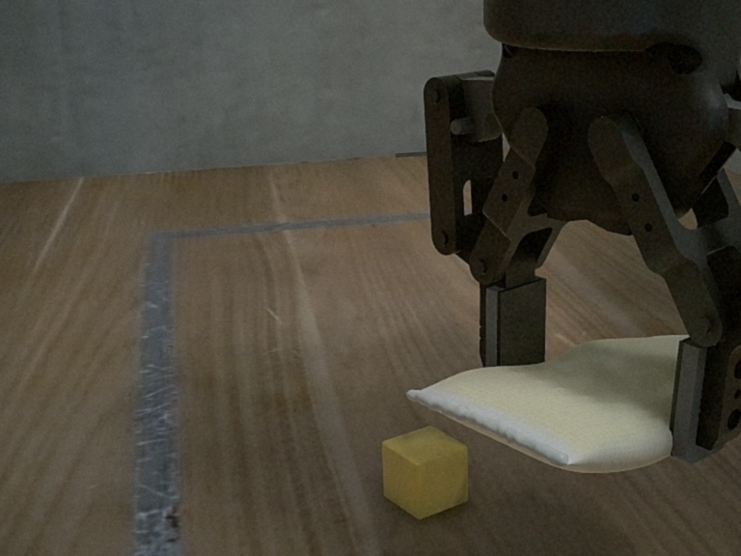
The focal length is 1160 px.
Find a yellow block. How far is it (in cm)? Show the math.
Location: (408, 478)
Endpoints: (423, 427), (427, 517)
Apparent size = √((427 − 423)² + (517 − 427)²) = 90 px
True size ≈ 3.8 cm
Depth = focal length × true size / apparent size = 1160 × 3.8 / 90 = 49.0 cm
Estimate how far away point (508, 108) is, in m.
0.36
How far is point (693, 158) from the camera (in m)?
0.31
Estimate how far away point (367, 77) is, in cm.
108.4
